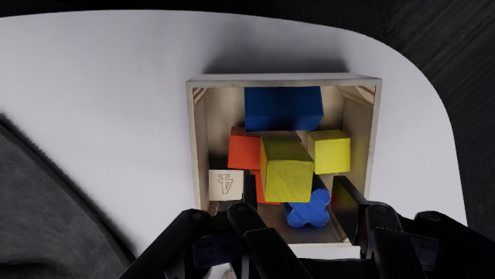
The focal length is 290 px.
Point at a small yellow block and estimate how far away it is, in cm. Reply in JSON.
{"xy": [334, 160], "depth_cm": 23.6}
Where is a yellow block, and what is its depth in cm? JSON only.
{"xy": [281, 174], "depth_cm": 17.6}
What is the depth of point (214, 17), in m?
0.23
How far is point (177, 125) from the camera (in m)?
0.26
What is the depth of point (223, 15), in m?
0.23
